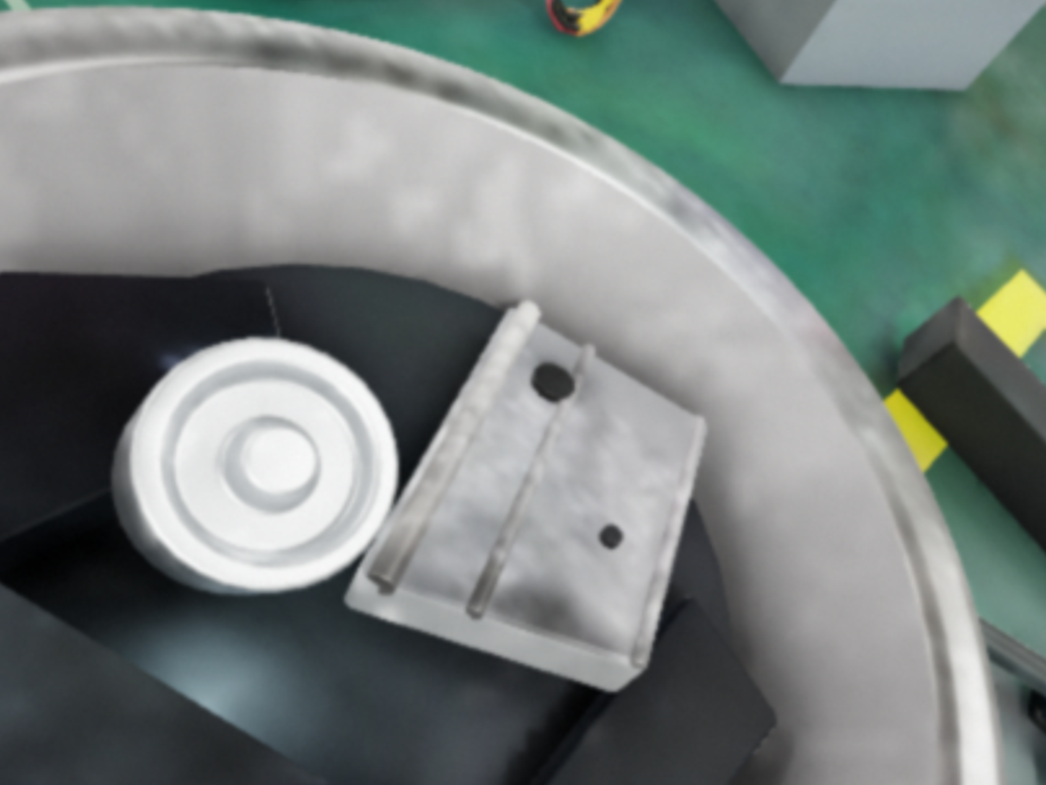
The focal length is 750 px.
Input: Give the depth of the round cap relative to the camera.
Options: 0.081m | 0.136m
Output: 0.081m
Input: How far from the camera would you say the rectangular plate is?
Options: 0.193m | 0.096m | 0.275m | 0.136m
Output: 0.096m
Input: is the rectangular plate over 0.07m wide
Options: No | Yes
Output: No
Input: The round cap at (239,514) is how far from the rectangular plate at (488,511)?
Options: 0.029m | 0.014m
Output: 0.029m
